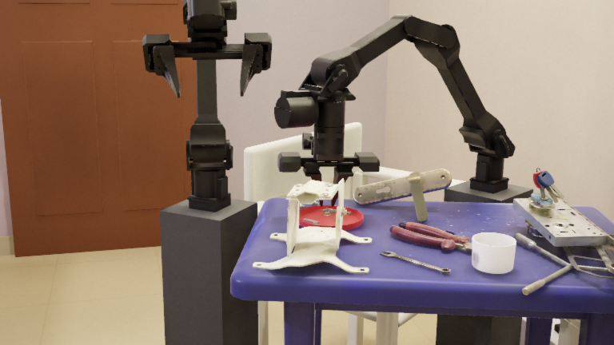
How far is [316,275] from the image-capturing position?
42.63 inches

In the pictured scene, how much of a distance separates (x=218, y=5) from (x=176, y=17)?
2141 millimetres

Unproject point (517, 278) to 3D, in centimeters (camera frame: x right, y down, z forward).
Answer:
(31.7, 15.9, 107.8)

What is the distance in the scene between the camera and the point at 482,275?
1.088 metres

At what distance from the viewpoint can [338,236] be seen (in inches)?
45.12

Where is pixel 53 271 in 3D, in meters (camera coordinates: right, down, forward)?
(-1.051, 0.410, 2.977)

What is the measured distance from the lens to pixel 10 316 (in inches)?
100.53

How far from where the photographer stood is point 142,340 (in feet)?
7.829

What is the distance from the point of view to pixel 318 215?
4.493 feet

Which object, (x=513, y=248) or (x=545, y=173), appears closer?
(x=513, y=248)

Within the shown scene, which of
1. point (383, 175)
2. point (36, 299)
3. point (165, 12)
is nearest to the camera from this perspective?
point (383, 175)

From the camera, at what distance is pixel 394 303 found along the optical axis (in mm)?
1066

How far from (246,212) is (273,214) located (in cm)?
7.6

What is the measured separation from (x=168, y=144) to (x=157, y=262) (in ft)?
1.711

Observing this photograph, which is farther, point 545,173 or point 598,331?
point 545,173

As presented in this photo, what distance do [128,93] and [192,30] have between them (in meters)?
2.125

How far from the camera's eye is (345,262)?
113.5 cm
